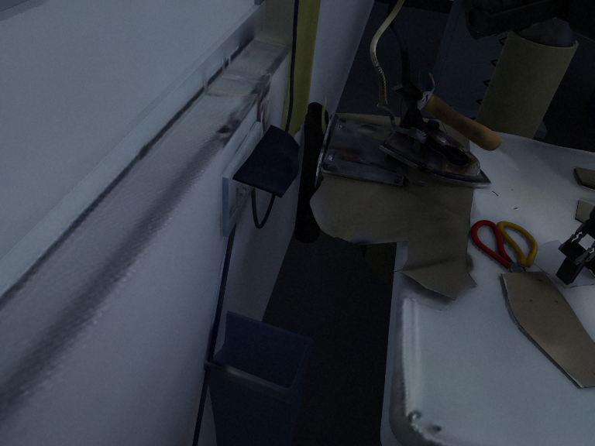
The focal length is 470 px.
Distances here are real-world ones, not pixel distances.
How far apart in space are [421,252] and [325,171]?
248mm

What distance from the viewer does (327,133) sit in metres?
0.998

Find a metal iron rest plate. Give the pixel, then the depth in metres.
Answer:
(354,150), 0.951 metres

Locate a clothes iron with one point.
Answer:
(414, 150)

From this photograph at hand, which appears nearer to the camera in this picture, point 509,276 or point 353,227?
point 509,276

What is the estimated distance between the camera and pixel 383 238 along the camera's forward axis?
786 millimetres

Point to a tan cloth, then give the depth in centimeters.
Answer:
(430, 200), 85.0 centimeters

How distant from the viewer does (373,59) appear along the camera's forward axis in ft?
2.505

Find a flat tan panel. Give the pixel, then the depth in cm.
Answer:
(562, 325), 65.2 cm

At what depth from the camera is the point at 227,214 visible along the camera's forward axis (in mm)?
788

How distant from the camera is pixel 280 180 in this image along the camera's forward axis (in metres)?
0.771

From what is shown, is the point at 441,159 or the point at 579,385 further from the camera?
the point at 441,159

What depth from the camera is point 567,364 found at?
604mm

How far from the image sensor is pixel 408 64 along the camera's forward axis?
800 millimetres

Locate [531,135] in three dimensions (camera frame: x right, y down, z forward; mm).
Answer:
(608, -227, 1211)

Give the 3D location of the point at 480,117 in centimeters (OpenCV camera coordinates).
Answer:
(48.8, -28.2, 123.9)

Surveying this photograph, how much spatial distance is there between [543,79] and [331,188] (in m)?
0.627

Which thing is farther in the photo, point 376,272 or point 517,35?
point 376,272

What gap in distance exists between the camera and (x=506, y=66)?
1.130m

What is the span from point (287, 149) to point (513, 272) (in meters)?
0.429

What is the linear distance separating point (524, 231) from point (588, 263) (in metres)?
0.107
